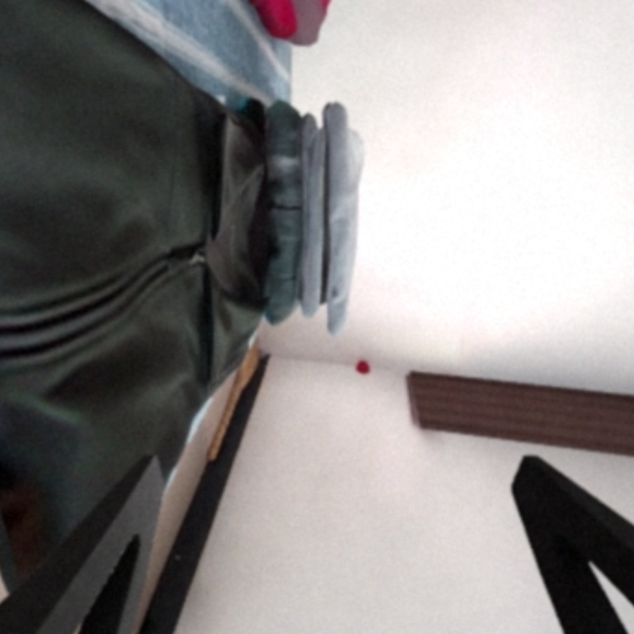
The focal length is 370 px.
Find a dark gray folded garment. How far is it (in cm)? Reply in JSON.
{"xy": [283, 173], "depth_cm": 42.7}
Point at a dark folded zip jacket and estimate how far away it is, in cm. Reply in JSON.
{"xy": [45, 330], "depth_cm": 13.4}
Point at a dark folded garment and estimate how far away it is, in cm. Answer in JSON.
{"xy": [259, 224], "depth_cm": 44.5}
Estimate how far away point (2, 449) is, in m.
0.121
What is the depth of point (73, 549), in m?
0.061
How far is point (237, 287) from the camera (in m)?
0.393
